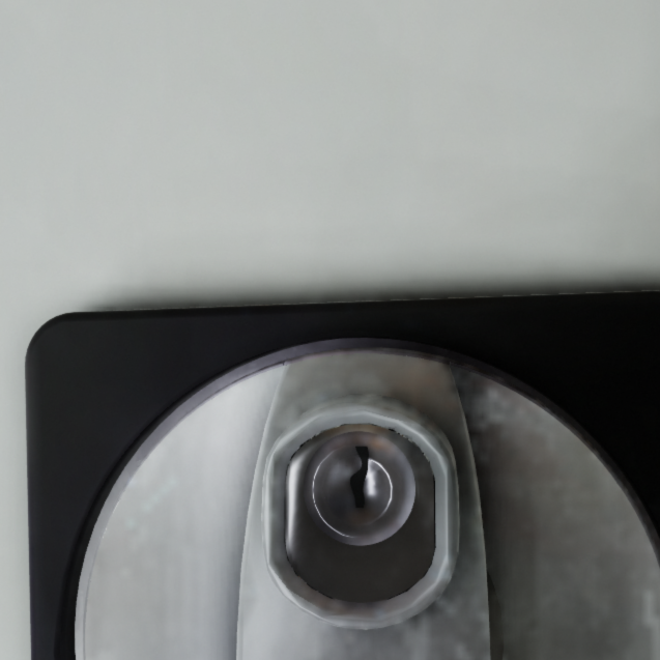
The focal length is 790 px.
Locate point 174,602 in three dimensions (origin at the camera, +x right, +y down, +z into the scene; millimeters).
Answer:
(-20, 35, 103)

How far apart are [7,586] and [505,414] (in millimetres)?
71

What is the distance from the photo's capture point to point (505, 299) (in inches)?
3.77

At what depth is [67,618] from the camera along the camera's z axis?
0.341ft

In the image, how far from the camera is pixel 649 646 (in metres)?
0.094

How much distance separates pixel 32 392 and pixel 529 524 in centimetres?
6.6

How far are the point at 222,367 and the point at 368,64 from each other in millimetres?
44

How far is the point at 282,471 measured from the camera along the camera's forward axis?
0.086m

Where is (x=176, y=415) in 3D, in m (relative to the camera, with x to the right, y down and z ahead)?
(-0.020, 0.011, 0.101)

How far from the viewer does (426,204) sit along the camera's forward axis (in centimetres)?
10.1

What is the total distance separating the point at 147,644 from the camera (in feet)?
0.336

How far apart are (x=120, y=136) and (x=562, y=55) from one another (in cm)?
5.9

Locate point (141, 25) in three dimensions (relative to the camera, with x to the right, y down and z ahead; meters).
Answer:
(-0.026, -0.041, 0.106)

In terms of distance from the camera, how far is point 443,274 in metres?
0.101

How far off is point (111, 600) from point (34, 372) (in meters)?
0.031

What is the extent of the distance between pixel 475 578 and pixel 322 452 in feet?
0.070

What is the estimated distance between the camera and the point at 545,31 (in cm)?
9.9

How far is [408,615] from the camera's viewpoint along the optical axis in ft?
0.272
